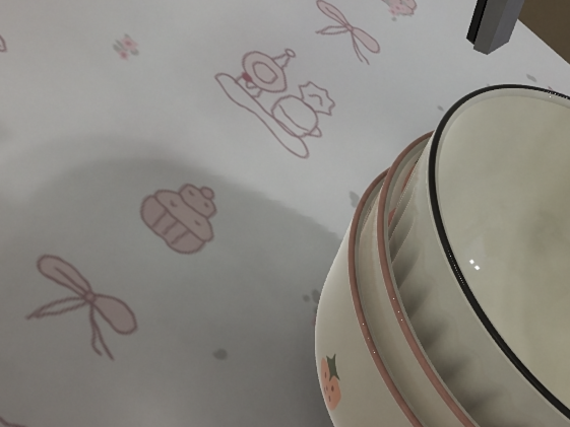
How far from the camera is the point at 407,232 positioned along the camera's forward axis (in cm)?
27.4

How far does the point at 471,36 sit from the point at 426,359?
8.3cm

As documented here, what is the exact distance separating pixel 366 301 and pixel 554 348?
85 millimetres

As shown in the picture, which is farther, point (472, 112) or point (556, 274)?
point (556, 274)

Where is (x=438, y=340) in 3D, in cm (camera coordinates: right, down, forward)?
(3.7, 3.1, 26.0)

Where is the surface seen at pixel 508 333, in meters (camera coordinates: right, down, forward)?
(0.068, 0.037, 0.329)

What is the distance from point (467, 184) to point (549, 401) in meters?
0.10

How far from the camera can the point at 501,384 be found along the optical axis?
9.68 inches

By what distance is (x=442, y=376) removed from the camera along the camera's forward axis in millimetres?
263

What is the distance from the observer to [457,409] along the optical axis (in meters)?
0.25

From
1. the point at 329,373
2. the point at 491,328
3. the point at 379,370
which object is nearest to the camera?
the point at 491,328

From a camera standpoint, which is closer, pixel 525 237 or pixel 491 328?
pixel 491 328

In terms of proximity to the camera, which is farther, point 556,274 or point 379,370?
point 556,274

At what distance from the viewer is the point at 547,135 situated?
324mm

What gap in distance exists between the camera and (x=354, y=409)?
0.929ft

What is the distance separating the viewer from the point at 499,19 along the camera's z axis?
0.873 feet

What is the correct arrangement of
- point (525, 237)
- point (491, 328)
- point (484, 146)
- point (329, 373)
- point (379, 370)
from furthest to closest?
point (525, 237) > point (484, 146) > point (329, 373) > point (379, 370) > point (491, 328)

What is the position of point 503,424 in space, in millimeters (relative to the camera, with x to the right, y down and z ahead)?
(52, 50, 254)

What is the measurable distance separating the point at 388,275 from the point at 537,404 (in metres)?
0.05

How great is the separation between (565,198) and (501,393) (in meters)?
0.11

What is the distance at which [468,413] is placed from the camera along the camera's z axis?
26.3 cm

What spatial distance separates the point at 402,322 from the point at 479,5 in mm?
81

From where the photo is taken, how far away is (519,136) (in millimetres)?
321
